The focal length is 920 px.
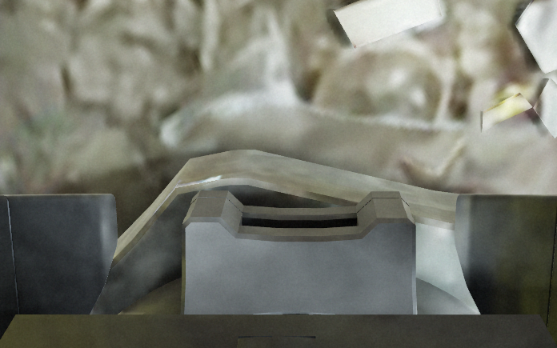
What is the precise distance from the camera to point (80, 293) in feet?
0.53

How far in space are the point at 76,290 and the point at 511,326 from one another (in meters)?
0.09

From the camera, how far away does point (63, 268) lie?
0.15 meters

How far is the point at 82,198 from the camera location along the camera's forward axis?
0.520 ft

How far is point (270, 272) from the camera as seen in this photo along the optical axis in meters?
0.17

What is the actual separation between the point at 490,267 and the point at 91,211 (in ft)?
0.23

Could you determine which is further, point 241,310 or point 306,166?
point 306,166

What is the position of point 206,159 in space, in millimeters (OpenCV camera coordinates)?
(-17, -3, 212)

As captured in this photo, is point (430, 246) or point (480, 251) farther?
point (430, 246)

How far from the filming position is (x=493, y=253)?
0.16 metres

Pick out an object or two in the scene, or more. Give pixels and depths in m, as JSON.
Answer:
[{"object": "white chip", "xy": [394, 6], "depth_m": 0.221}]

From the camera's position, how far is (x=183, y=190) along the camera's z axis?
19.3 centimetres

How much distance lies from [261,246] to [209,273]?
0.42 inches

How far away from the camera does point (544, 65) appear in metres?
0.23

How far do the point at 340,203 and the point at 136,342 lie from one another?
116mm

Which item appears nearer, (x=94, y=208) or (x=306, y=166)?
(x=94, y=208)

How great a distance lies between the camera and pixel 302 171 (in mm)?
207

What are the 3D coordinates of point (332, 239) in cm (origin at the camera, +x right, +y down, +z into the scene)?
(1.0, 1.2, 16.5)
